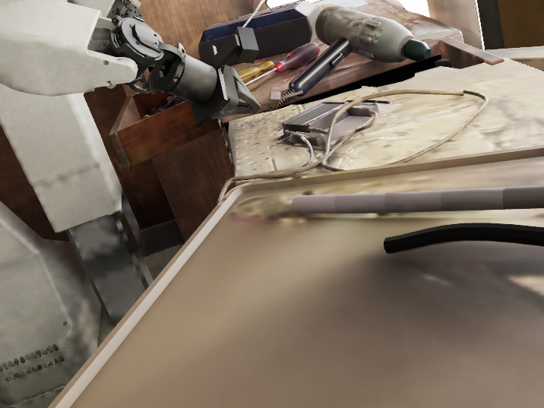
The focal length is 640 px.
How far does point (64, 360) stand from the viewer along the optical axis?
53.92 inches

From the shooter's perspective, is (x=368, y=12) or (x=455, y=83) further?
(x=368, y=12)

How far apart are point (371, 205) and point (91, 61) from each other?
43.0cm

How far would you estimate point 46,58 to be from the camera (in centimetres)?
77.1

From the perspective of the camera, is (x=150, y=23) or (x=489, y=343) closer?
(x=489, y=343)

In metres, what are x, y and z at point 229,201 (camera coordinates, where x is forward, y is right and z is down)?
(0.639, -0.042, -0.002)

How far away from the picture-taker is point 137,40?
78.5cm

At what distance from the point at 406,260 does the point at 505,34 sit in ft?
2.770

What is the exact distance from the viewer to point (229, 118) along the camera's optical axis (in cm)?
113.2

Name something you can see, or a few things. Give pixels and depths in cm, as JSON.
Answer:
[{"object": "long grey tube", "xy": [475, 200], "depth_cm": 46.9}, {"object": "red handled screwdriver", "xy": [297, 59], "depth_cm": 123.6}, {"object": "cable", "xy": [285, 173], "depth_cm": 75.8}]

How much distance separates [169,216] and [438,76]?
1.918 metres

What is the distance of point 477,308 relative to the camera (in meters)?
0.384

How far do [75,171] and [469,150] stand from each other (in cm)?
95.3

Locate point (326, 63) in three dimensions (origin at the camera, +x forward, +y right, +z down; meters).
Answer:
(1.092, 0.093, -0.241)

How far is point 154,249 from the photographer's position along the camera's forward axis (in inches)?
98.78

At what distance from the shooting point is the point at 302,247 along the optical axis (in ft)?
1.693

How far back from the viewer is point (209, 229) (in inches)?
23.46

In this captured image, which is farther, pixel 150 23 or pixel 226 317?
pixel 150 23
